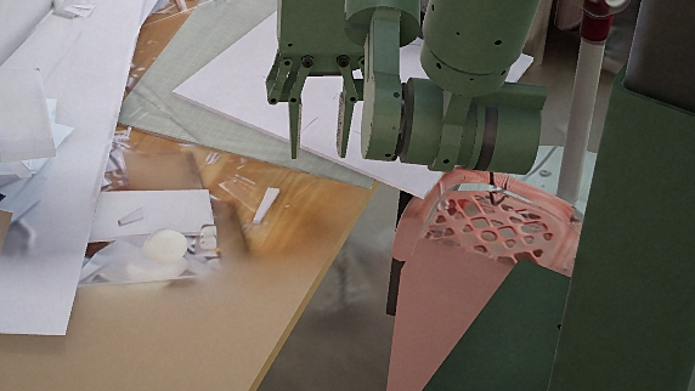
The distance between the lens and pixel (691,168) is 151 cm.
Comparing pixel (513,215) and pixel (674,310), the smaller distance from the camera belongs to pixel (674,310).
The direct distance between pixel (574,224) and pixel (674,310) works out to 66 cm.
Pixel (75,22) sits 180 cm from the camera.
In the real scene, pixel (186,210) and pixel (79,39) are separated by 31 cm, point to point.
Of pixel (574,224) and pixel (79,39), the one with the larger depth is pixel (574,224).
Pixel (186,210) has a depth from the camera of 157 cm.
